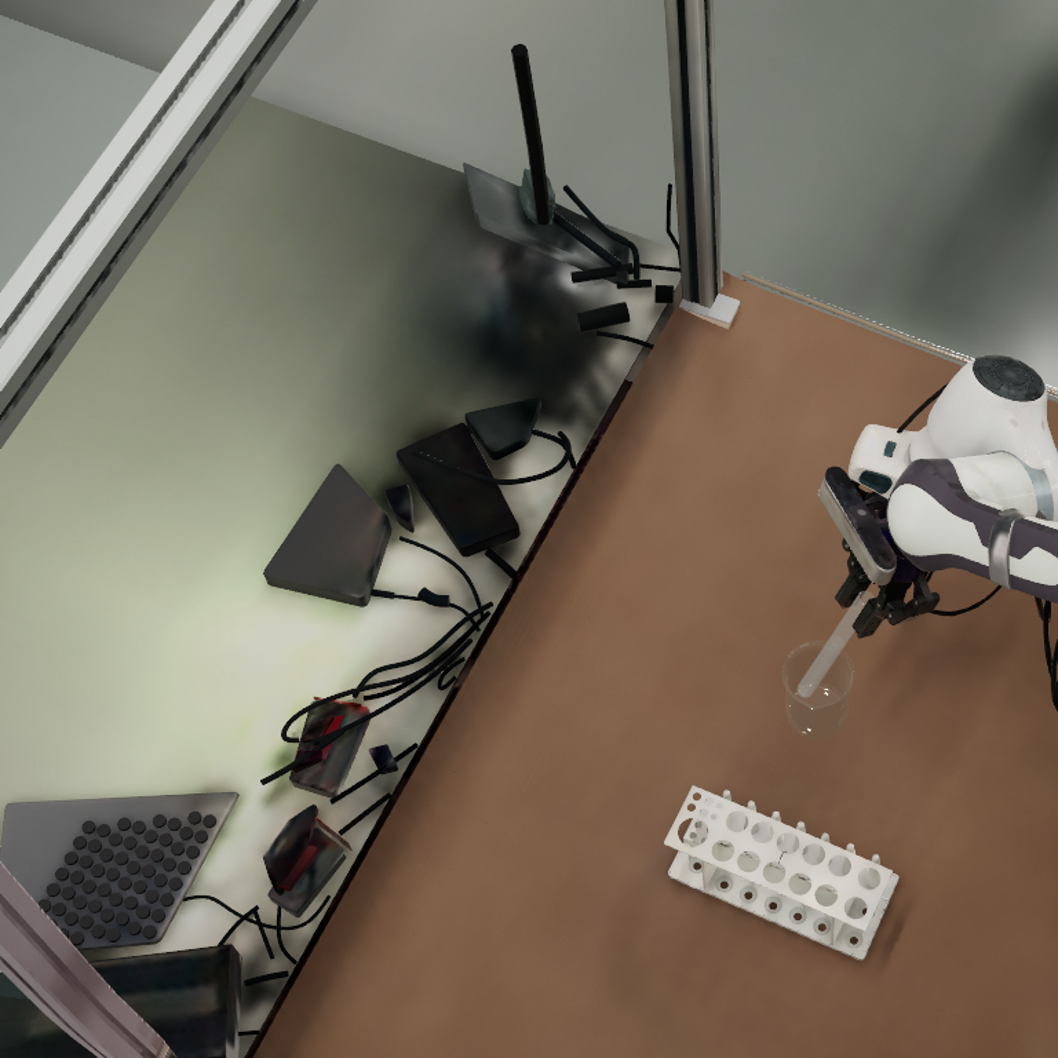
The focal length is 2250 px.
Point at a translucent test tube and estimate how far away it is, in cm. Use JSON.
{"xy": [824, 664], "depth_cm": 236.4}
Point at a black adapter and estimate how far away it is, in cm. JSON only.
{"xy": [504, 433], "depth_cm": 263.2}
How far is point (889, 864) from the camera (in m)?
2.39
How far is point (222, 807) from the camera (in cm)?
243.1
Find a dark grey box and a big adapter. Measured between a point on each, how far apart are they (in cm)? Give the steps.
Dark grey box: pixel (336, 564), depth: about 255.2 cm
Big adapter: pixel (477, 515), depth: about 257.6 cm
Offset in the image plane: about 16.6 cm
Depth offset = 257.6 - 255.2 = 2.4 cm
Distance = sqrt(offset in the image plane^2 + depth offset^2) = sqrt(16.6^2 + 2.4^2) = 16.8 cm
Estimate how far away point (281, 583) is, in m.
2.55
